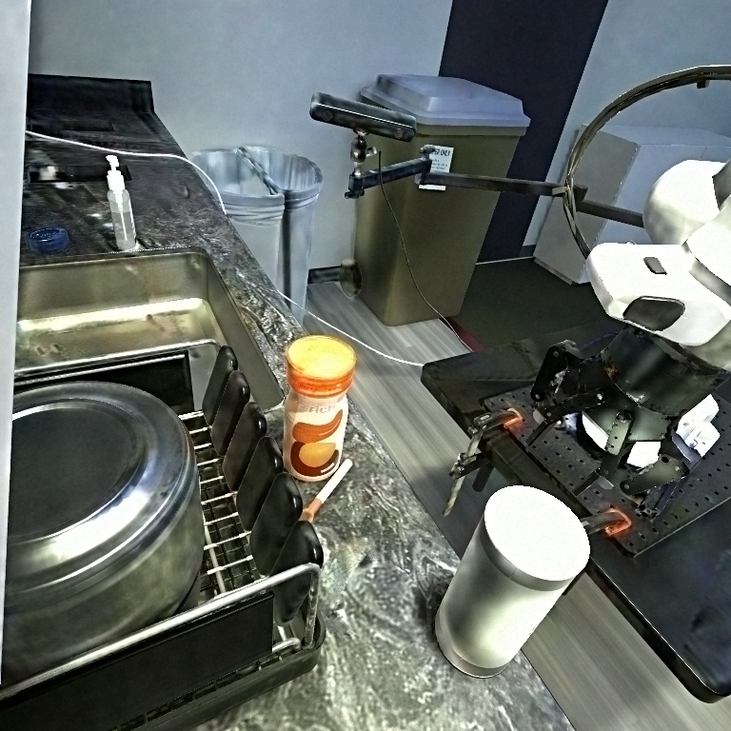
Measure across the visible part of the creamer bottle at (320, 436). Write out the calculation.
Real size ≈ 6.9 cm
Edge pixels: (283, 433), (343, 438)
Apparent size = √((343 − 283)² + (438 − 433)²) = 60 px
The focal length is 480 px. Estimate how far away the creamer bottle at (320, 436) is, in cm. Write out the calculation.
Depth = focal length × real size ÷ apparent size = 480 × 6.9 ÷ 60 = 55.2 cm
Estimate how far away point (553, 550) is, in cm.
35.0
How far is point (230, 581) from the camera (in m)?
0.468
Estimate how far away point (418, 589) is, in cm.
49.8
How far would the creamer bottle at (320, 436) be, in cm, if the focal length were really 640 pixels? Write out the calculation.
Depth = focal length × real size ÷ apparent size = 640 × 6.9 ÷ 60 = 73.6 cm
